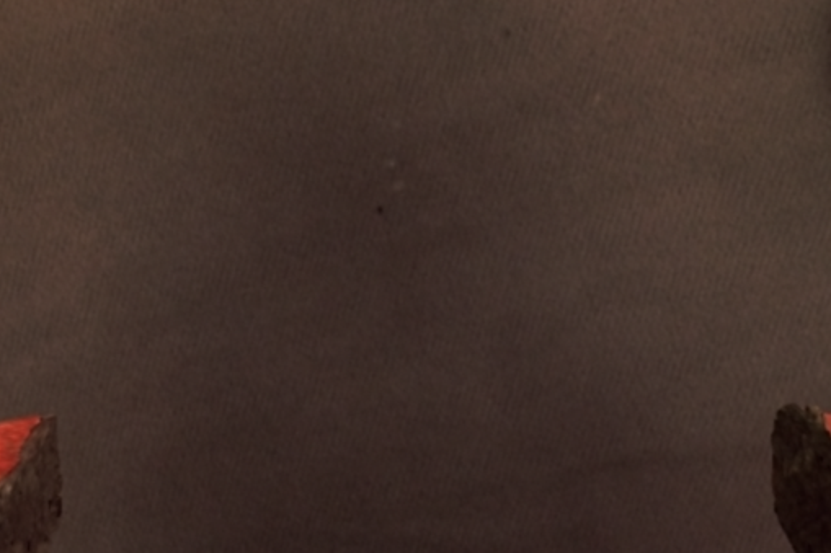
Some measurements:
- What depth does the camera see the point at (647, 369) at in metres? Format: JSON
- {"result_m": 0.19}
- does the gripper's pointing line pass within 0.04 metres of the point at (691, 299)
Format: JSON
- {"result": false}
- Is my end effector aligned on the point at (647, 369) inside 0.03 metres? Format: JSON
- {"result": false}
